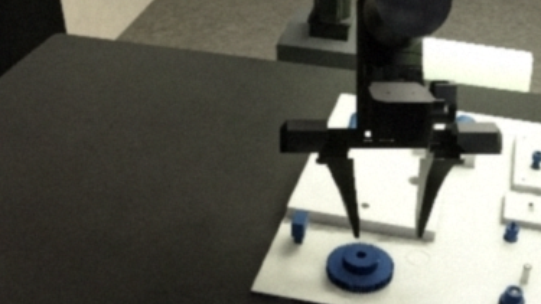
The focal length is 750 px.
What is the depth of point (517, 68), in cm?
115.4
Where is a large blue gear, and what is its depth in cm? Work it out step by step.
Pixel: (351, 262)
Opposite edges: (326, 268), (393, 268)
Size in the image = 393 - 326 = 67 px
Actual size ~ 6.1 cm
Depth = focal length * actual size / size in the image = 750 * 6.1 / 67 = 68.3 cm
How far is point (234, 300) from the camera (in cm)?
66.0
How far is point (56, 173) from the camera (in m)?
0.79
